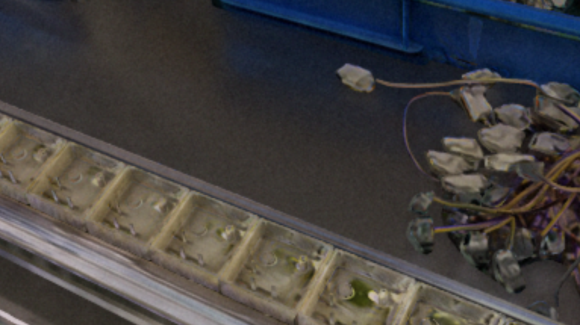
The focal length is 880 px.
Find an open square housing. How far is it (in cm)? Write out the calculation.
Location: (359, 287)
Edges: (313, 287), (396, 322)
Size in the image = sqrt((396 - 313)^2 + (322 - 287)^2) = 90 px
Physical size: about 5.1 cm
Distance = focal length * physical size / size in the image = 880 * 5.1 / 90 = 49.9 cm
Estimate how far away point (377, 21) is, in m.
0.823
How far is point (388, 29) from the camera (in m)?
0.823
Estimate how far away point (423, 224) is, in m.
0.659
